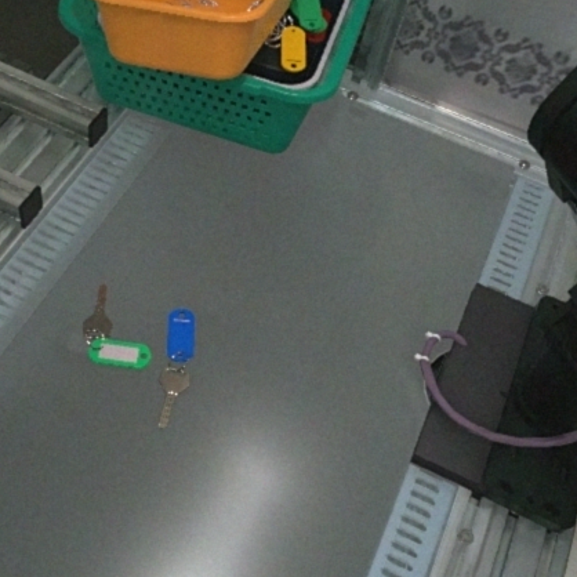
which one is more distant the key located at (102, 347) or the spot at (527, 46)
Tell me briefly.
The spot at (527, 46) is farther.
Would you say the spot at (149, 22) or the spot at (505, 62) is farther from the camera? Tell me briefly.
I'd go with the spot at (505, 62).
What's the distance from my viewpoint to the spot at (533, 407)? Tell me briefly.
It's 67.5cm away.
